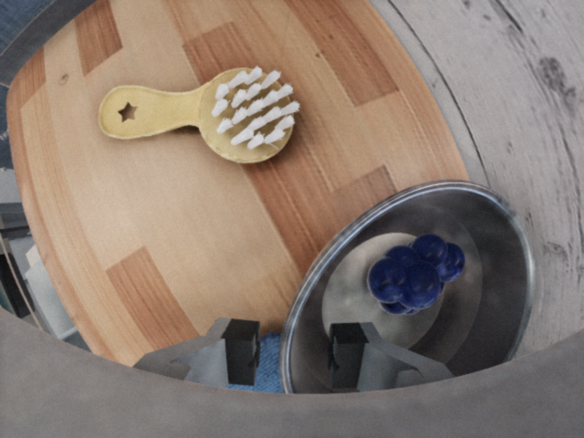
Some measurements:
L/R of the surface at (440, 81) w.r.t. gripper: right
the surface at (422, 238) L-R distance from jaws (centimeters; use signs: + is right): 5.3
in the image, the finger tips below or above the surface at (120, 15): below
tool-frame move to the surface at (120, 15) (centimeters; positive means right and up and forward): (-10.5, 16.6, 1.8)
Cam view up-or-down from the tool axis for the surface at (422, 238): up
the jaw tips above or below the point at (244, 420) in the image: above
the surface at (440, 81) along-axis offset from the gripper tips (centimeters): 2.6
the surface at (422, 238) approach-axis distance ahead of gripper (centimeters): 1.4
